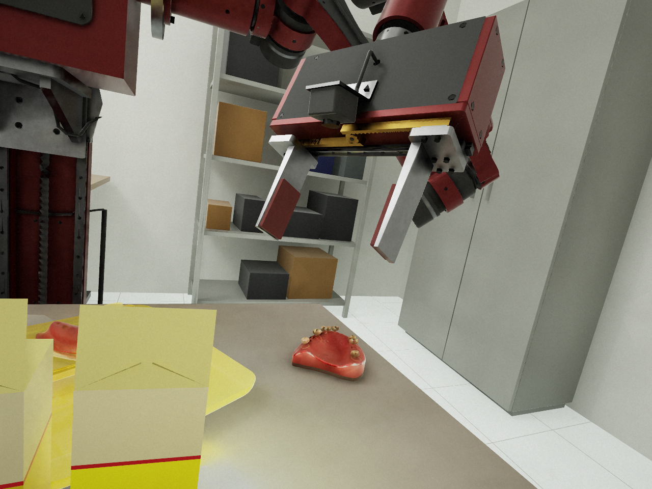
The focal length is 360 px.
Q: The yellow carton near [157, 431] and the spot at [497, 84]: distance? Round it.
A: roughly 28 centimeters
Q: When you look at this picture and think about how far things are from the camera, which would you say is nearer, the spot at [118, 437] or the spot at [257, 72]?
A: The spot at [118, 437], it seems.
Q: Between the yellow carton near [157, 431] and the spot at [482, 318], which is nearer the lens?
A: It's the yellow carton near [157, 431].
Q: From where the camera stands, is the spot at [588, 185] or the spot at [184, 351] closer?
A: It looks like the spot at [184, 351] is nearer.
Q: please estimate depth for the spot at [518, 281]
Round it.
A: The spot at [518, 281] sits about 162 centimeters away.
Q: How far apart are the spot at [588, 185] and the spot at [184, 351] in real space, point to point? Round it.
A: Estimated: 174 centimeters.
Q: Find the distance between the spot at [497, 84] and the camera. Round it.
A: The camera is 24 centimeters from the spot at [497, 84].
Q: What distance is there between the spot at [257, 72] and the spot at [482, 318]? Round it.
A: My estimate is 173 centimeters.
